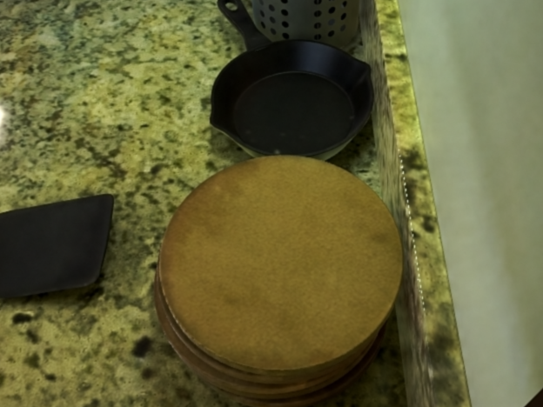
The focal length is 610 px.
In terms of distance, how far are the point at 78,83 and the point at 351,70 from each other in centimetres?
29.3

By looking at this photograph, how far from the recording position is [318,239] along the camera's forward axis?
0.447 meters

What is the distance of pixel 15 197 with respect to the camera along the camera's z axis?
586 mm

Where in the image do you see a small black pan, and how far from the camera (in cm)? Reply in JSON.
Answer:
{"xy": [275, 77], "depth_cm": 65.1}

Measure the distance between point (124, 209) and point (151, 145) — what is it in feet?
0.254

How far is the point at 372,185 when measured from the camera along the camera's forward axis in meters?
0.571

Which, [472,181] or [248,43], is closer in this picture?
[472,181]

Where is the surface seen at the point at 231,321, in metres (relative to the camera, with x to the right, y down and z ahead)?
(-0.027, 0.080, 0.414)

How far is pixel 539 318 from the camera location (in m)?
0.249

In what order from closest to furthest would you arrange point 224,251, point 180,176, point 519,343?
point 519,343 → point 224,251 → point 180,176

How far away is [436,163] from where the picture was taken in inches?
16.87

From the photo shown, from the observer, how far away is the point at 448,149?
1.288 feet

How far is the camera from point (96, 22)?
724 mm

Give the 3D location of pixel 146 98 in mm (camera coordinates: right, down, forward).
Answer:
(-131, -110, 650)

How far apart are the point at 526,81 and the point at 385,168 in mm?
272

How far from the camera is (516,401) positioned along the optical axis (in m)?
0.278

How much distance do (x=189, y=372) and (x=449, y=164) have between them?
0.835ft

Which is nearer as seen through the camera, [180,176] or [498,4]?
[498,4]
